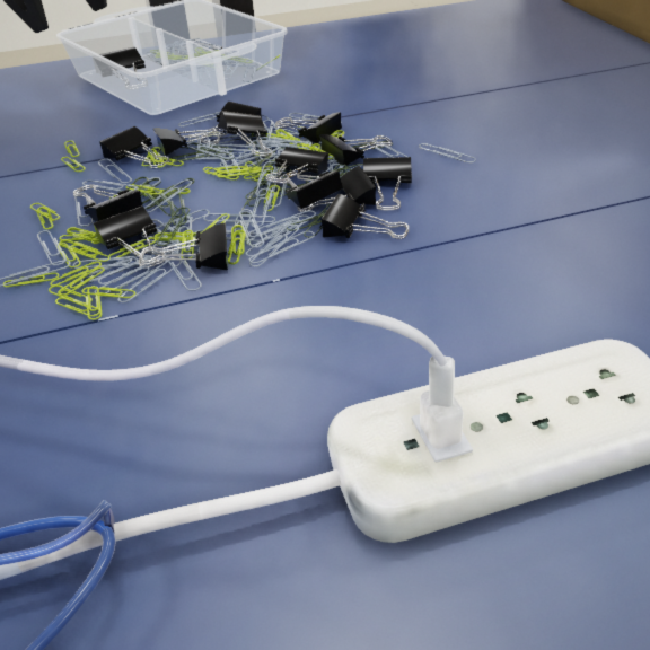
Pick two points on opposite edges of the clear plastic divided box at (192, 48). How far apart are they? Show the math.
Physical span ~ 18.4 cm
Endpoints: (81, 77), (283, 26)
Apparent span = sqrt((283 - 81)**2 + (77 - 26)**2) = 208 px
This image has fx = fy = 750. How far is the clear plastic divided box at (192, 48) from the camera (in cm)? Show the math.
Distance from the camera = focal length * physical span / apparent span = 750 * 18.4 / 208 = 66.3 cm
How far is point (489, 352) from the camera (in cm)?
36.7
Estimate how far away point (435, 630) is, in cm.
25.6
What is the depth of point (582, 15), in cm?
77.6
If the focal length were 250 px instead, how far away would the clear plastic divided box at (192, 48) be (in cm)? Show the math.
Distance from the camera = focal length * physical span / apparent span = 250 * 18.4 / 208 = 22.1 cm
